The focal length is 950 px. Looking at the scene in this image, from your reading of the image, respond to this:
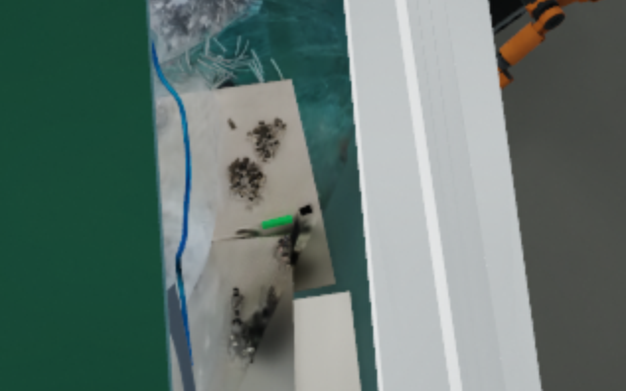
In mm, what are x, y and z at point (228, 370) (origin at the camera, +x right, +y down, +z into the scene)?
(-150, 314, 1788)

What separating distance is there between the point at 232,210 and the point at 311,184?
0.16 metres

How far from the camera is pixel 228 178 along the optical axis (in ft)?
6.18

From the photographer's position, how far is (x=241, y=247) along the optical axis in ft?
6.05

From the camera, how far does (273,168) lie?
1.90 m

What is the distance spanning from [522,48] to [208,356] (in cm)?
80.8

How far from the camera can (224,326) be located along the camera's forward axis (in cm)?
180.5

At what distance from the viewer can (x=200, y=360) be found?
1.79 metres

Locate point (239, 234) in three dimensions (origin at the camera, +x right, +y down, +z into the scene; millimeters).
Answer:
(-137, 72, 1860)

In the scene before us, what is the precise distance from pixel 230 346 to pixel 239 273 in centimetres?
13.4

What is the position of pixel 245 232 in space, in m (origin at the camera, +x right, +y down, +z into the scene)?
(-0.126, 0.068, 1.862)

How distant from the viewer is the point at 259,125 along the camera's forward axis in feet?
6.28

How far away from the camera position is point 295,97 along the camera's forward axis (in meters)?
1.94

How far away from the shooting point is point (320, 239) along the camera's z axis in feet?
6.15

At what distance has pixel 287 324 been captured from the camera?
71.61 inches
